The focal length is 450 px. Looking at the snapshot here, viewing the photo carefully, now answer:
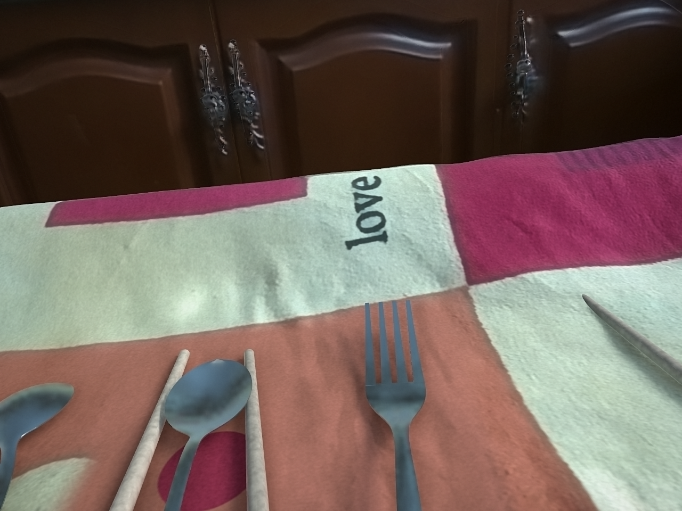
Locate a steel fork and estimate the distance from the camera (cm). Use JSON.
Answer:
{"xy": [400, 399], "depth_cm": 17.6}

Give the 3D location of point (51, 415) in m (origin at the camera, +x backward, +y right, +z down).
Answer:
(-0.180, -0.115, 0.064)

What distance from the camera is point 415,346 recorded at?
20.0 centimetres

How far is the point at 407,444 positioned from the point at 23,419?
0.15m

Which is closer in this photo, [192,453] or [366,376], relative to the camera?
[192,453]

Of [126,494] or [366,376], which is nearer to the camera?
[126,494]

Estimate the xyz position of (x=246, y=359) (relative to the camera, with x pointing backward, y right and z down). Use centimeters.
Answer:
(-20.6, -4.3, 4.7)

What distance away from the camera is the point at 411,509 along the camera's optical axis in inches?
4.77

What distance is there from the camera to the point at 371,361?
7.71 inches

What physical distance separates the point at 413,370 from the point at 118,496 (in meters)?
0.11

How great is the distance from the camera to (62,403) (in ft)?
0.61

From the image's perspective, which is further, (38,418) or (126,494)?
(38,418)

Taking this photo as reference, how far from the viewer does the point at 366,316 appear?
8.43 inches

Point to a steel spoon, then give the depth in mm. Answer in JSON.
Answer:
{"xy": [208, 386], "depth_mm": 192}

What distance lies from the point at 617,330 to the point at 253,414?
163mm

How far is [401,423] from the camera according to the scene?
0.16 meters

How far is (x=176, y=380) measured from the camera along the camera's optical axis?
0.646 feet

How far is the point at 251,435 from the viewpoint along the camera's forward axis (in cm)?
16.0

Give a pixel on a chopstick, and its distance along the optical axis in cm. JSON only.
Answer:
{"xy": [152, 437], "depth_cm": 16.5}
